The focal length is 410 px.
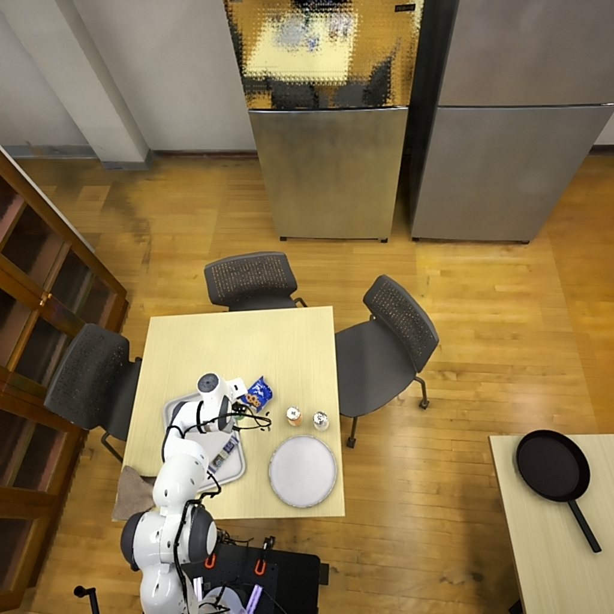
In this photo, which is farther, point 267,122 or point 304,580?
point 267,122

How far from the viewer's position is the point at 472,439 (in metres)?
2.277

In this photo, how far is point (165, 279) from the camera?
299.4 centimetres

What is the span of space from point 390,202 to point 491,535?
1945 mm

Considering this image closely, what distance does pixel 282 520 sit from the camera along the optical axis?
2165mm

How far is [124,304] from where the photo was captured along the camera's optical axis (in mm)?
2865

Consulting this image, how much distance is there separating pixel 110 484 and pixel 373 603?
5.106ft

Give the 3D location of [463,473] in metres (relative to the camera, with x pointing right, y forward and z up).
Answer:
(0.850, 2.197, -0.902)

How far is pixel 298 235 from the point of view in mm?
2954

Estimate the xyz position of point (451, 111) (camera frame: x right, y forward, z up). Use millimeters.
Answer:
(718, 2018, 975)

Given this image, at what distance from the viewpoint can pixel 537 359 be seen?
246.4 centimetres

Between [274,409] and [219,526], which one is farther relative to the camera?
[219,526]

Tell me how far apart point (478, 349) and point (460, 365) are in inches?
6.34

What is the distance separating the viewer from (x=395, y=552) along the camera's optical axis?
205.0 cm

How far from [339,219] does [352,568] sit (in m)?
2.042

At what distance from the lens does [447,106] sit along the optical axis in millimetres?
2016

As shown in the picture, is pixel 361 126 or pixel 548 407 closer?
pixel 361 126
